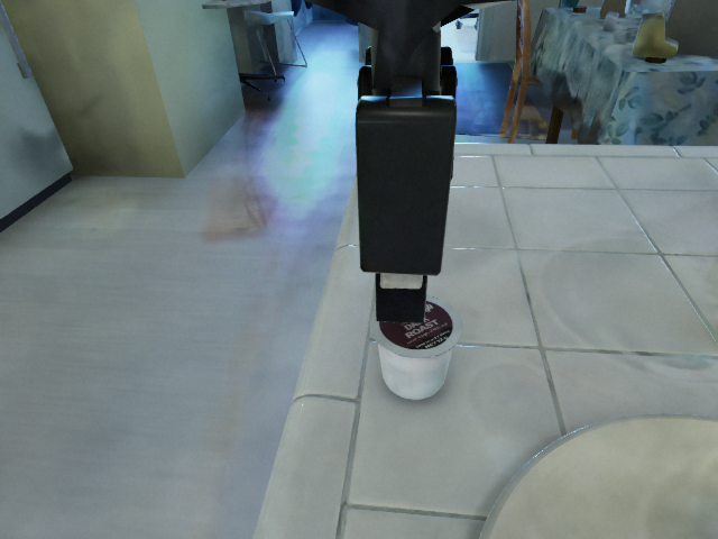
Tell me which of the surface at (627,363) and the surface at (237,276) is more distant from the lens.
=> surface at (237,276)
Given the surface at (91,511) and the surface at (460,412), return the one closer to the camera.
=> surface at (460,412)
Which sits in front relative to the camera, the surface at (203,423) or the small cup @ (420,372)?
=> small cup @ (420,372)
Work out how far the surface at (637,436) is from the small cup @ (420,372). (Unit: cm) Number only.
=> 10.5
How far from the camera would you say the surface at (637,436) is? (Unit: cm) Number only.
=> 22.2
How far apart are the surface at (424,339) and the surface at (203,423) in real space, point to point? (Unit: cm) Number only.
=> 126.3
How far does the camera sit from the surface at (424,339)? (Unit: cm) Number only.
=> 25.1
